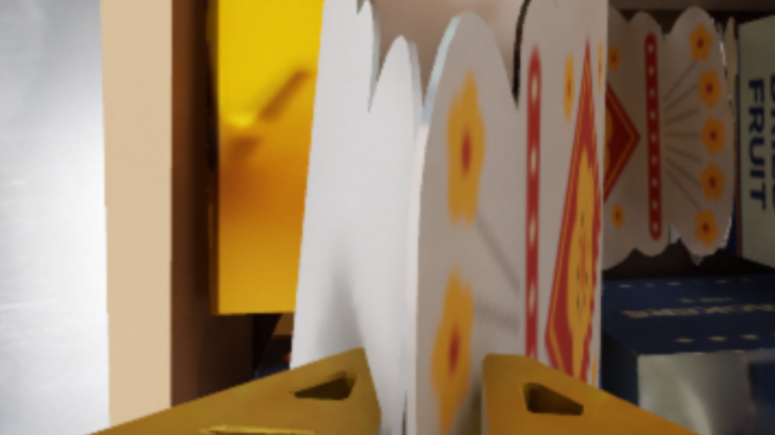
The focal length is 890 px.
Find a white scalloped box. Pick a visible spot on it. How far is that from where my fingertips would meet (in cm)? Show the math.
Where the fingertips would meet: at (439, 385), depth ≈ 9.7 cm
White scalloped box: at (434, 253), depth ≈ 7.2 cm
Forward = object depth − fingertip depth = 7.2 − 9.7 = -2.5 cm
Right of the fingertips ≈ -0.1 cm
Down from the fingertips ≈ -1.8 cm
Total distance = √(forward² + right² + down²) = √((-2.5)² + (-0.1)² + (-1.8)²) = 3.1 cm
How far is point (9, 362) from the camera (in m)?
0.43
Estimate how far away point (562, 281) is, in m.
0.14
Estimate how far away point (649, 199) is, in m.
0.36
